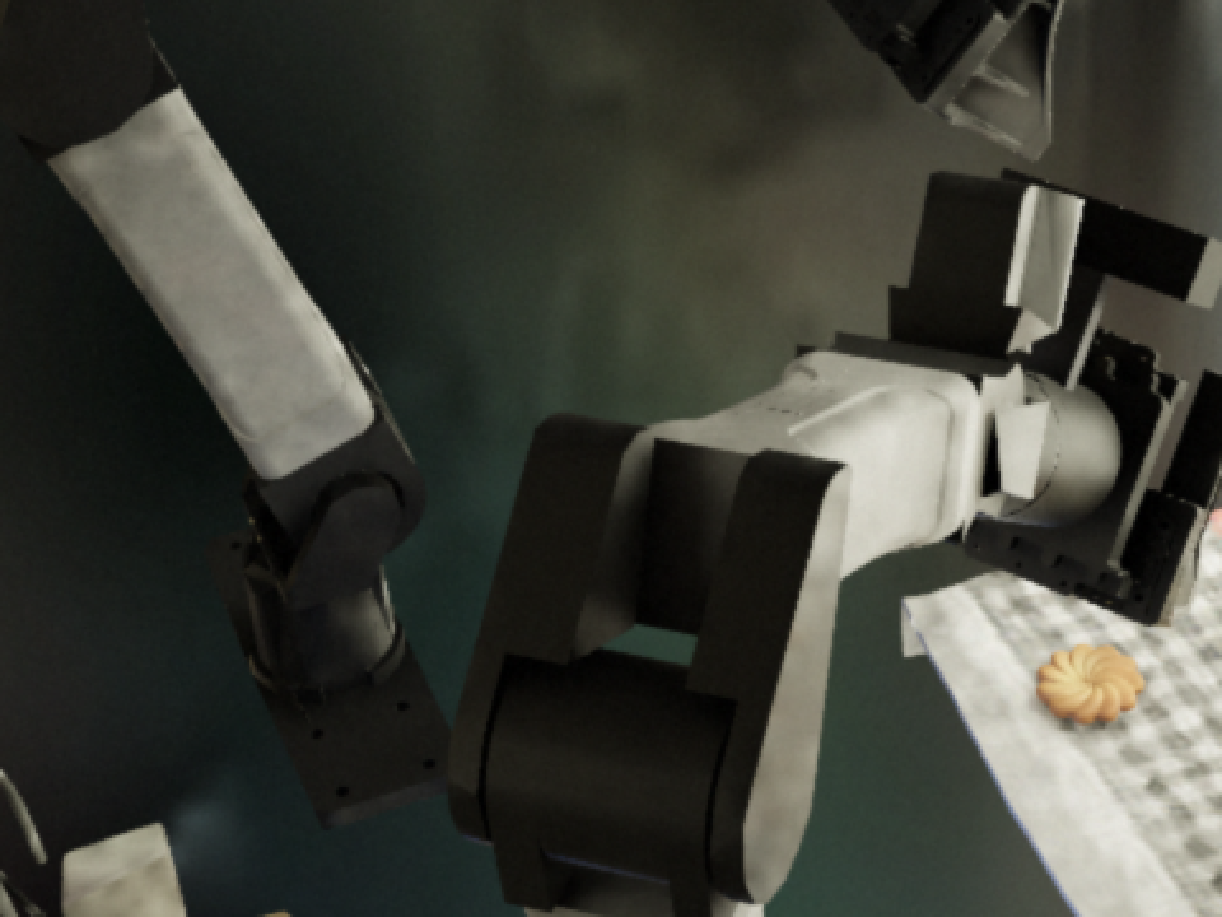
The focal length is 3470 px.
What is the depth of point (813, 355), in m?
1.16
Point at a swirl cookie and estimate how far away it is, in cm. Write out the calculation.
Pixel: (1093, 694)
Endpoints: (1036, 685), (1142, 685)
Apparent span = 1142 - 1036 = 106 px
Actual span ≈ 4.7 cm
Distance = focal length × actual span / apparent span = 3470 × 4.7 / 106 = 153.9 cm
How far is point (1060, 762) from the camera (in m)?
1.50
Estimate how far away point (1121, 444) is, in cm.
132.6
